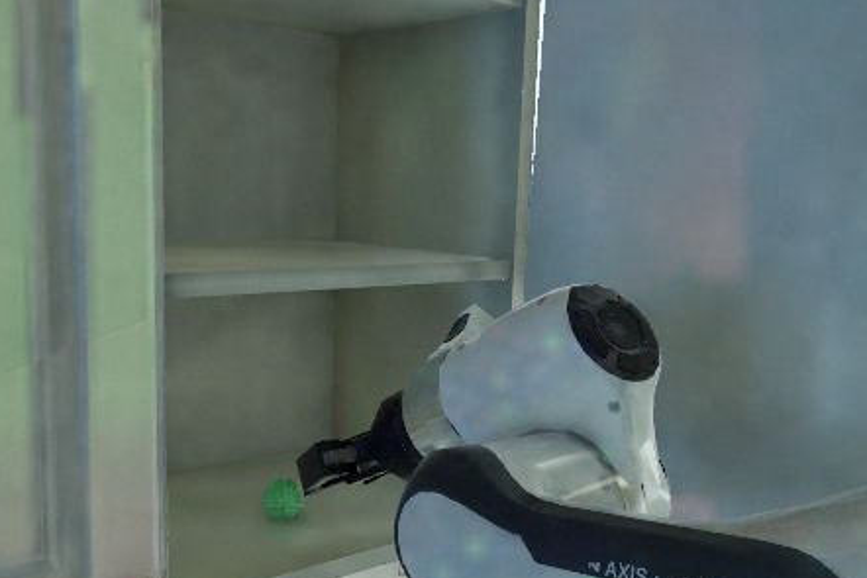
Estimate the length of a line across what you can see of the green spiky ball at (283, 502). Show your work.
Physical size: about 3.7 cm
Endpoints: (283, 480), (283, 519)
Apparent size = 519 - 480 = 39 px
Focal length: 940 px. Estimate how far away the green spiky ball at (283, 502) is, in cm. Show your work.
Distance from the camera = focal length * physical size / apparent size = 940 * 3.7 / 39 = 89.2 cm
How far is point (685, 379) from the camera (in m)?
0.752
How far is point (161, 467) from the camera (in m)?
0.664
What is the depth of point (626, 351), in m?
0.551
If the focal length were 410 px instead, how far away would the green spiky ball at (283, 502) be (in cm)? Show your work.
Distance from the camera = focal length * physical size / apparent size = 410 * 3.7 / 39 = 38.9 cm
